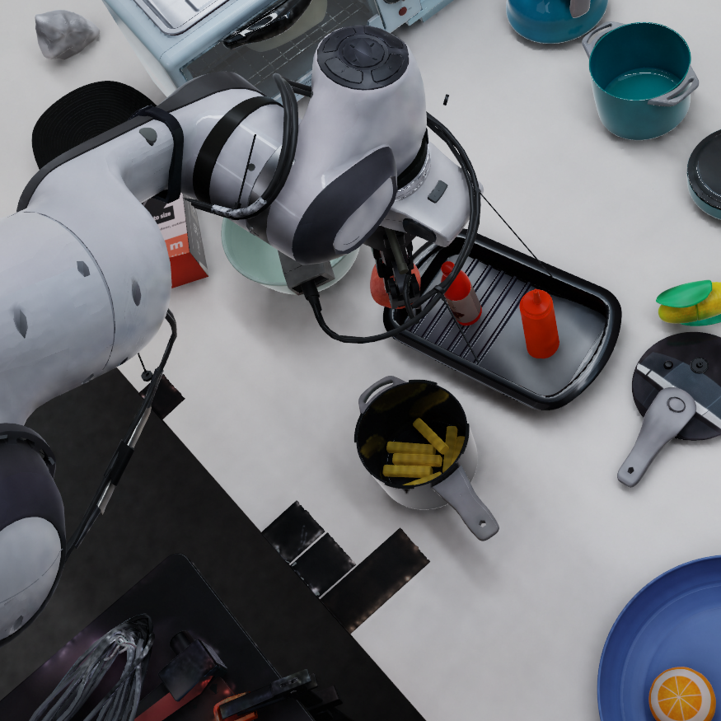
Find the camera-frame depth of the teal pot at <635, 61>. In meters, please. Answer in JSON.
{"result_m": 1.41}
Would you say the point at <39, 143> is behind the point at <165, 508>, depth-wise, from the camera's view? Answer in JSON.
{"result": false}
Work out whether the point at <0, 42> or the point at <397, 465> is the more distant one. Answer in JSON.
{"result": "point at <0, 42>"}
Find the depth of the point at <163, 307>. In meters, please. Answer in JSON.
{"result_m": 0.75}
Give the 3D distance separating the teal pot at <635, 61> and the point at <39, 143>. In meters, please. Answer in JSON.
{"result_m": 0.75}
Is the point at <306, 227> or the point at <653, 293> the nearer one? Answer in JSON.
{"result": "point at <306, 227>"}
